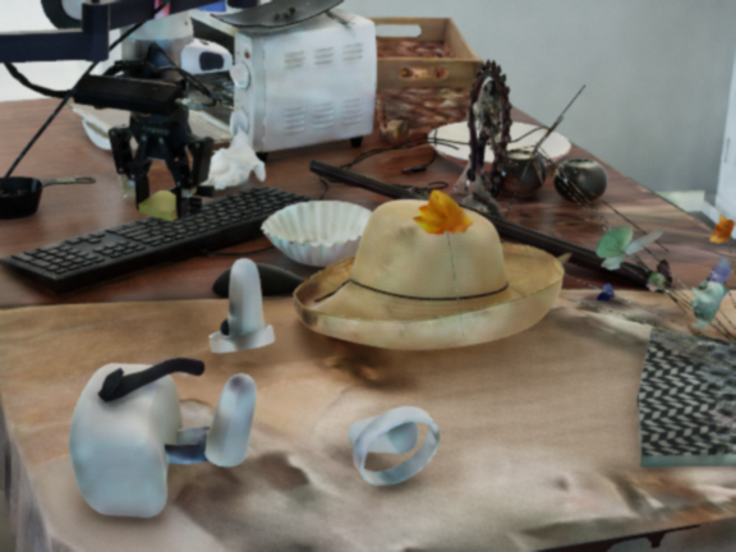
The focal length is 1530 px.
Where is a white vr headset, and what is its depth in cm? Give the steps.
Pixel: (116, 483)
Edges: (103, 513), (146, 365)
Size in pixels = √((146 − 103)² + (513 − 365)²) = 154 px
Actual size ≈ 15.0 cm
Depth = focal length × actual size ÷ size in pixels = 1530 × 15.0 ÷ 154 = 149.0 cm
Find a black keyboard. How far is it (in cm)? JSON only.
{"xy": [93, 265], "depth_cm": 192.5}
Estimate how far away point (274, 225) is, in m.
2.033
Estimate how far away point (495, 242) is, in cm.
174.2
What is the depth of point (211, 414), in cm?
160.1
